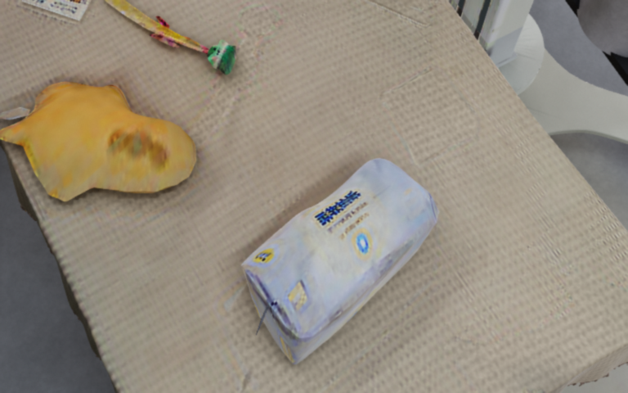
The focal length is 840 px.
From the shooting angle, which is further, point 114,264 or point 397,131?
point 397,131

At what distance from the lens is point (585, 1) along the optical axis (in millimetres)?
1105

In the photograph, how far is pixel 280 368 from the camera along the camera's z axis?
0.931 m

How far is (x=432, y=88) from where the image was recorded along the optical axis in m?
1.078

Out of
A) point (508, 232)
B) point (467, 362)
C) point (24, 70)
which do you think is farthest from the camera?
point (24, 70)

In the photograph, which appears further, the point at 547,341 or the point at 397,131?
the point at 397,131

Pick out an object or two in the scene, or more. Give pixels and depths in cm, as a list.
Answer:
- yellow plush toy [78,141]: 98.6 cm
- long thin toy [224,60]: 104.9 cm
- tissue pack [338,275]: 88.4 cm

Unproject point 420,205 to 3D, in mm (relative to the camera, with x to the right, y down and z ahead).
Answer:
(117, 9, 919)

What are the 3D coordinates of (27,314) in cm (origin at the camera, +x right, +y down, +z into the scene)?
(-56.3, 23.2, 165.1)

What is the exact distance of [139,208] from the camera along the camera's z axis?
100.7 cm

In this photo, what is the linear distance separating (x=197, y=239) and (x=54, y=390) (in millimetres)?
765

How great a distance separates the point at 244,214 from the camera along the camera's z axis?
100.5cm

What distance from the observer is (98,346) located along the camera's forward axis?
940 mm

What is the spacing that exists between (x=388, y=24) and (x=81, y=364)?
91.9 cm

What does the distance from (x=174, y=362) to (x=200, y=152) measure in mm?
260

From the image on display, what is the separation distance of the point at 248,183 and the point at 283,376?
23.7 centimetres

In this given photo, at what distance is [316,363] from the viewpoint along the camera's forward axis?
93.4cm

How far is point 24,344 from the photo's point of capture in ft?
5.338
